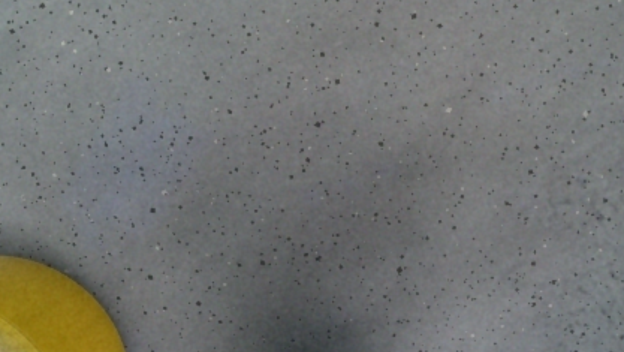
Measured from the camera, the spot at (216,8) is 9 inches away.
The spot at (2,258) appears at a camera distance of 10 inches.
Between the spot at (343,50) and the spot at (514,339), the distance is 6 inches.
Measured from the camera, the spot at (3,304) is 8 inches away.
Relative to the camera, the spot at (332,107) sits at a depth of 9 inches.
